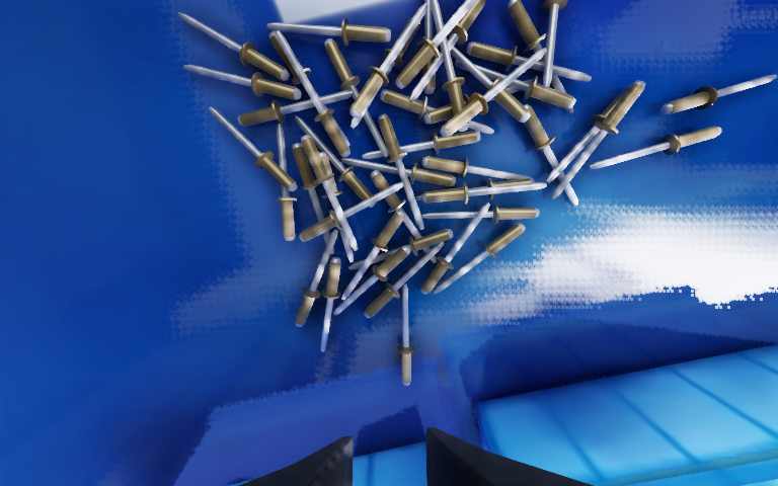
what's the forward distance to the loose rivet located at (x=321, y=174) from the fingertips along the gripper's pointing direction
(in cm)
The gripper's remaining advance to be level with the loose rivet located at (x=321, y=174) is 0.8 centimeters.
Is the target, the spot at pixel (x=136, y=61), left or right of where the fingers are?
To center on the spot at pixel (x=136, y=61), the arm must translate left.
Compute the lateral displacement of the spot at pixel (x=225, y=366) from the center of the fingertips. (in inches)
Lining my fingers up with the spot at pixel (x=225, y=366) takes a sideways move of 2.8 inches to the left.
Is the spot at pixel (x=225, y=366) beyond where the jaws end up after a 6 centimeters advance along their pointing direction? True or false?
False.
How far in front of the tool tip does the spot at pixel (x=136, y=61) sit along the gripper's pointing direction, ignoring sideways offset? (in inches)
Along where the gripper points, the separation between its tips and the spot at pixel (x=136, y=61) is 0.4 inches.
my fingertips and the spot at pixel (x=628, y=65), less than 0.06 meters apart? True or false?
False.
